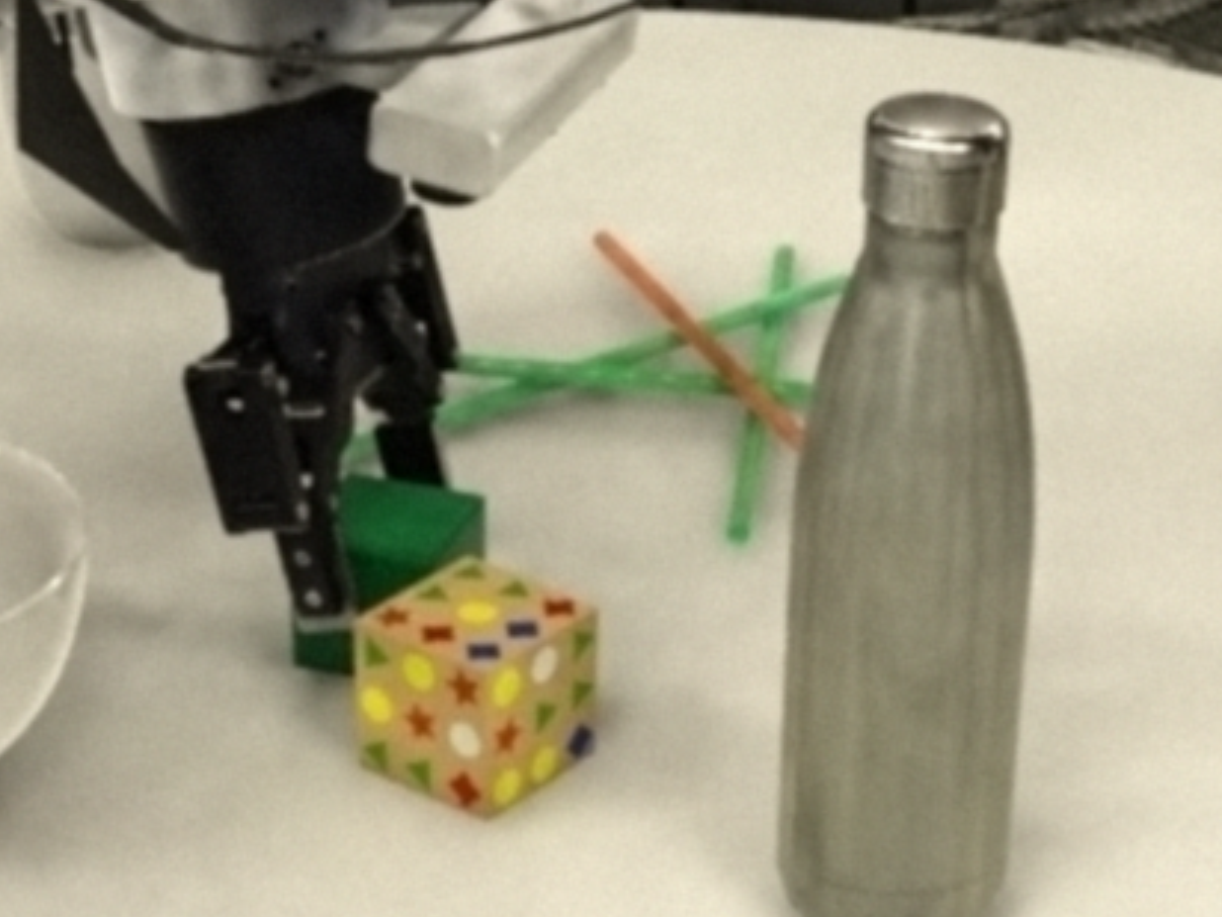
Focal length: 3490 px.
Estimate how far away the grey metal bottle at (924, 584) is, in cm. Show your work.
Real size: about 6.9 cm
Endpoints: (789, 576), (1031, 592)
Apparent size = sqrt((1031 - 789)^2 + (592 - 576)^2) = 243 px
Distance from the camera = focal length * real size / apparent size = 3490 * 6.9 / 243 = 99.1 cm
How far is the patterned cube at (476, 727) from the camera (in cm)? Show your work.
Real size: about 8.6 cm
Endpoints: (476, 558), (476, 819)
Apparent size = 819 - 558 = 261 px
Distance from the camera = focal length * real size / apparent size = 3490 * 8.6 / 261 = 115.0 cm
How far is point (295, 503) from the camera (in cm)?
107.1
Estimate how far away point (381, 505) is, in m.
1.148
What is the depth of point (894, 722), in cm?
98.1
